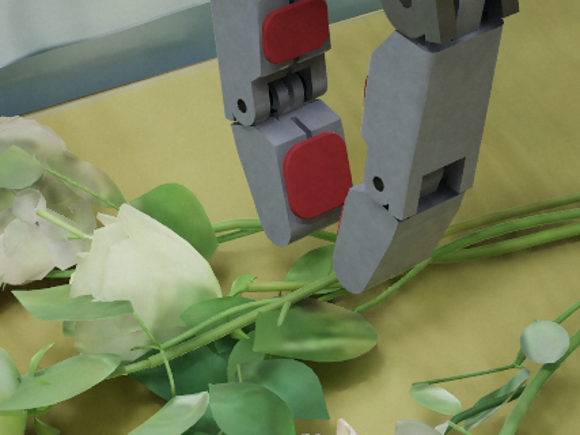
Query: Say the depth of the pink peony spray near (x=549, y=333). Use centimetres. A rough figure will do.
Result: About 67 centimeters
Query: the camera and the surface at (x=260, y=180) more than 140 centimeters apart? Answer yes or no.
Result: No
Query: Find the distance between the surface at (x=245, y=18) and the camera. Use centimetres. A rough figure will do.
Result: About 70 centimeters
